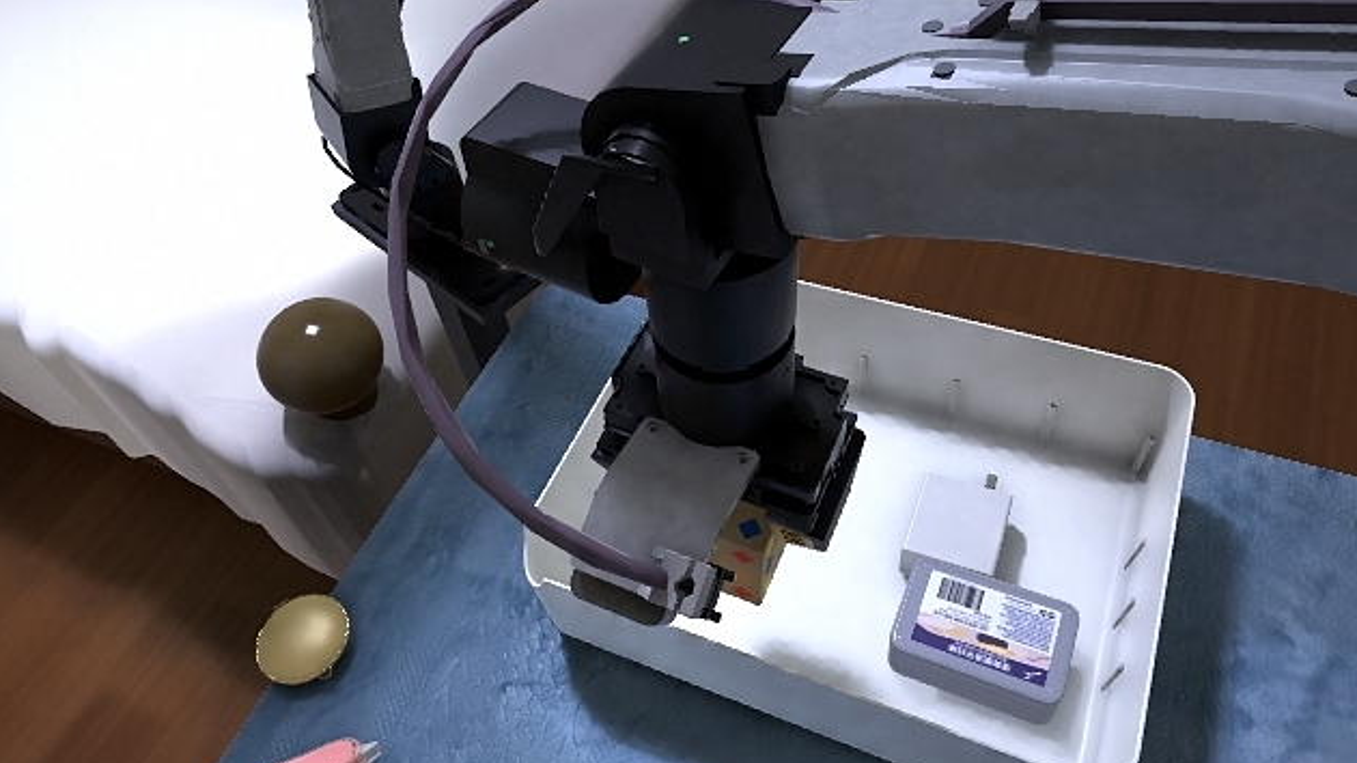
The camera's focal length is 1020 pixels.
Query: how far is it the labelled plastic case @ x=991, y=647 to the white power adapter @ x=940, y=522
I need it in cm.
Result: About 8.1cm.
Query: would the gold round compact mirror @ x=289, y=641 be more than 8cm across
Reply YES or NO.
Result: NO.
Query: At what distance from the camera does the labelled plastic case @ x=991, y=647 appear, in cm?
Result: About 54.4cm.
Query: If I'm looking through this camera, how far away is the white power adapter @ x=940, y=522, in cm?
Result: About 60.1cm.
